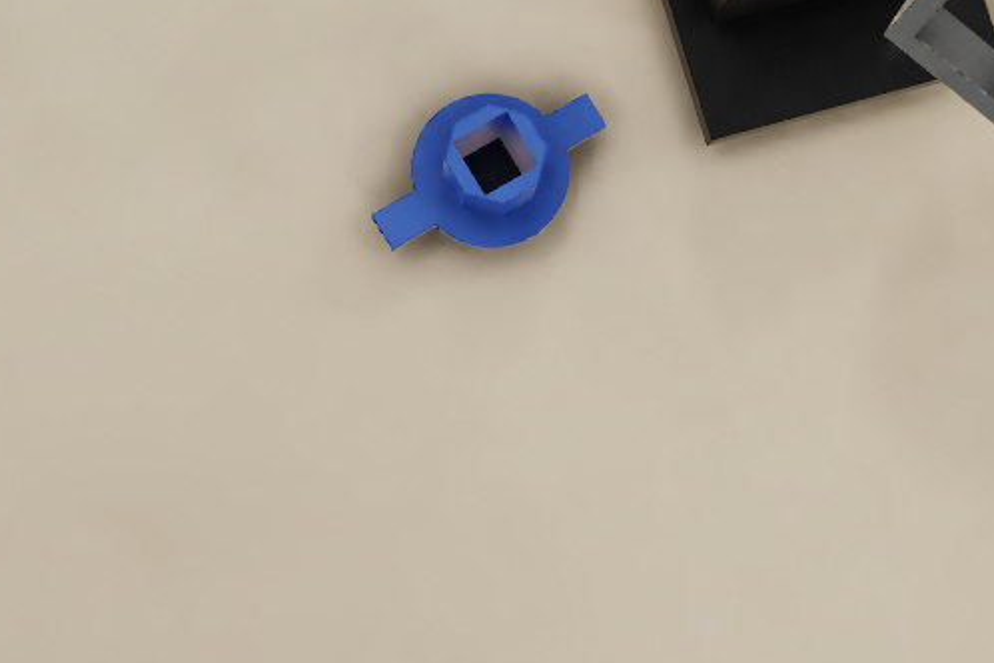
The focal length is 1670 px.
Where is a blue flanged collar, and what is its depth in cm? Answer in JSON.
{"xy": [458, 134], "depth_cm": 39.6}
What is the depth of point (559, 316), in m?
0.424
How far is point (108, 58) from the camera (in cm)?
41.1
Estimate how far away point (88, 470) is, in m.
0.397
